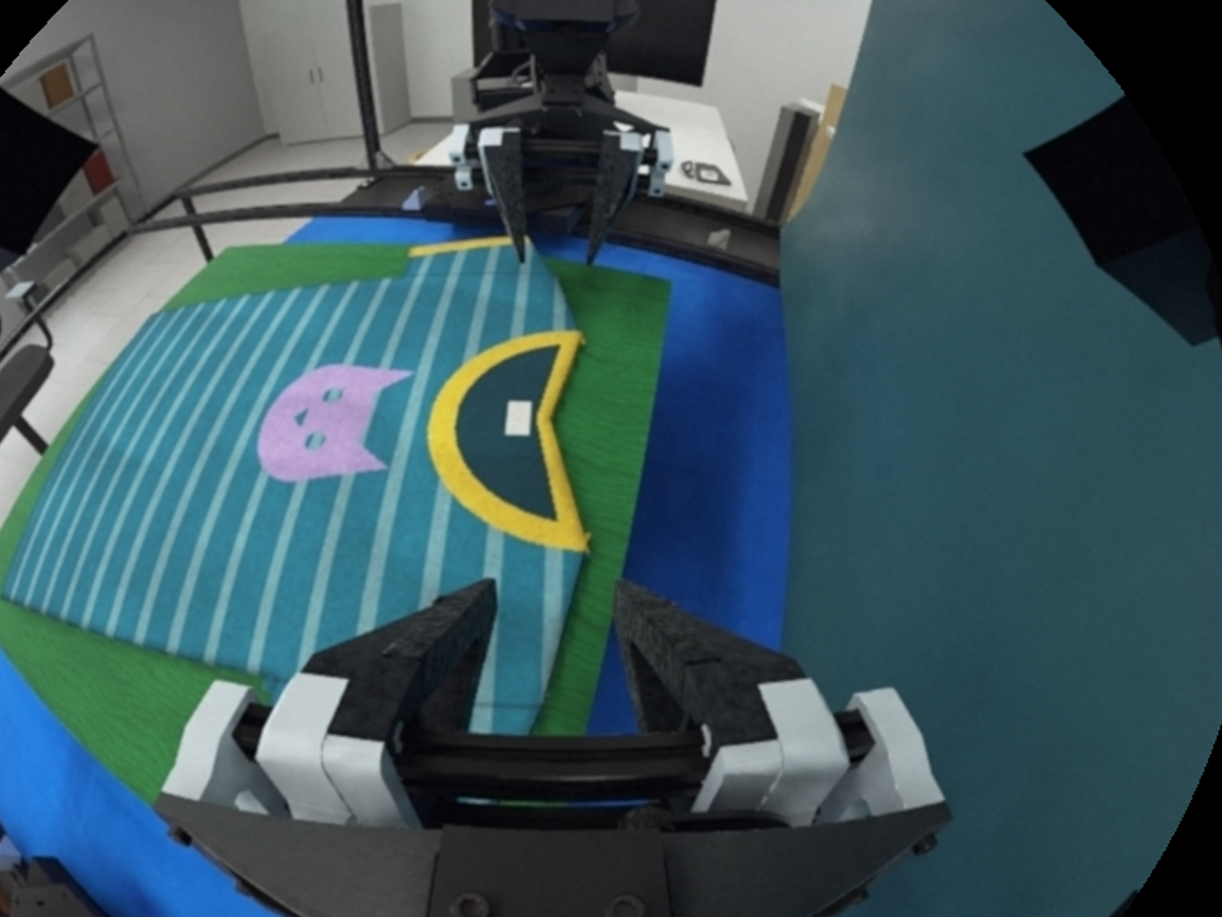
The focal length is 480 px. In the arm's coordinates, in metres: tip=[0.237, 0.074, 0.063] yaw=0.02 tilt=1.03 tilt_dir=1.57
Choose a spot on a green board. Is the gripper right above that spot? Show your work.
Green board: pixel (617, 414)
Spot straight below the gripper: (552, 621)
Offset right in the picture ≈ 0.034 m
Offset up in the picture ≈ 0.117 m
Picture right, in the arm's axes = (cos(yaw), sin(yaw)) = (cos(0.02), sin(0.02)) = (1.000, 0.020)
Picture up, in the arm's axes = (-sin(yaw), cos(yaw)) = (-0.020, 1.000)
Move = offset right × picture right + offset up × picture up = 0.034 × (1.000, 0.020) + 0.117 × (-0.020, 1.000) = (0.032, 0.118) m
Goal = tip + move = (0.237, 0.074) + (0.032, 0.118) = (0.269, 0.192) m
Length of the move = √(0.032² + 0.118²) = 0.122 m
Lined up (within 0.02 m)? 0.122 ≥ 0.02, so no
